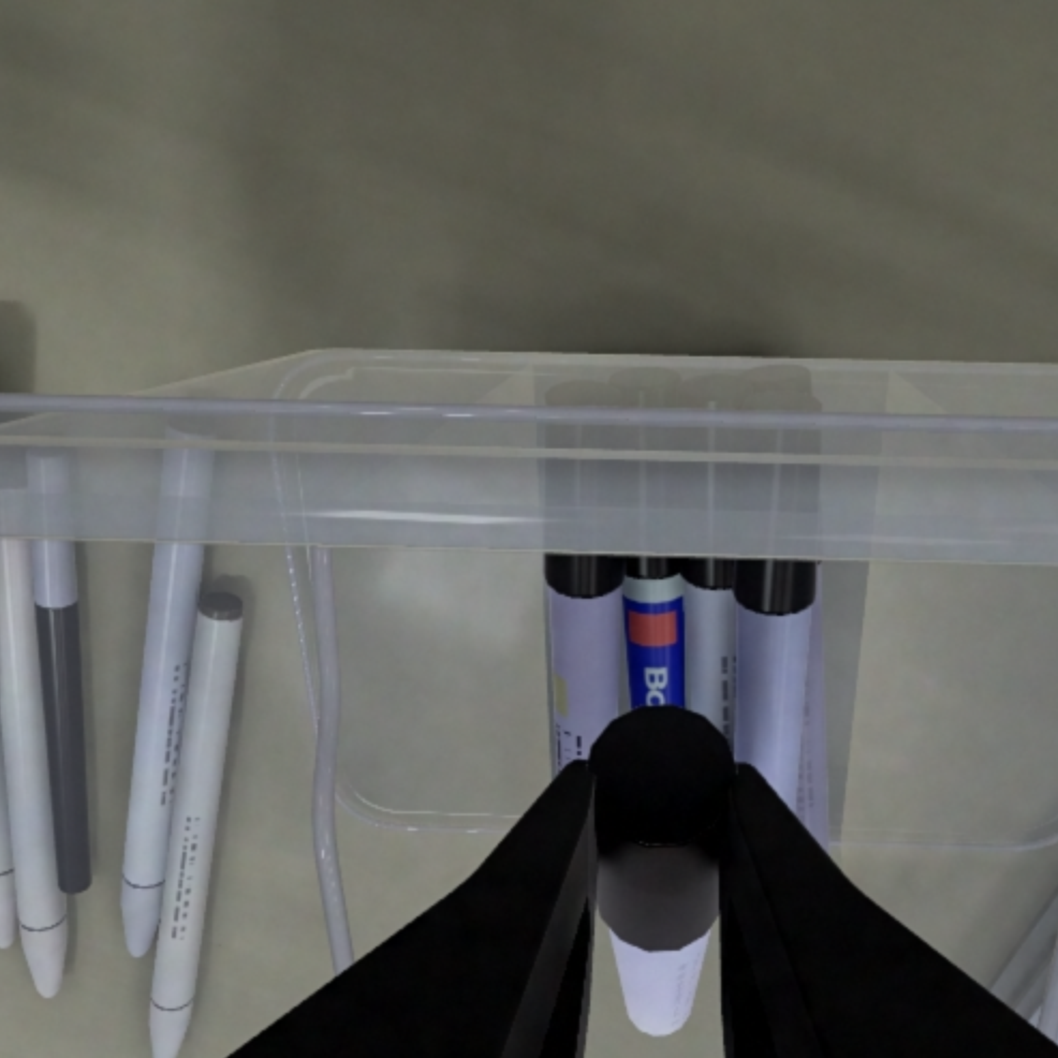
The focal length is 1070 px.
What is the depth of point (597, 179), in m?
0.228
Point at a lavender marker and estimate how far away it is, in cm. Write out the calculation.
Pixel: (769, 726)
Edge pixels: (736, 708), (802, 710)
Span in pixels = sqrt((802 - 736)^2 + (710 - 708)^2) = 66 px
Physical span ≈ 1.5 cm
Depth = focal length * physical span / span in pixels = 1070 * 1.5 / 66 = 24.3 cm
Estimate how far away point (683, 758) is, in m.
0.111
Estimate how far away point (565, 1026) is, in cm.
10.1
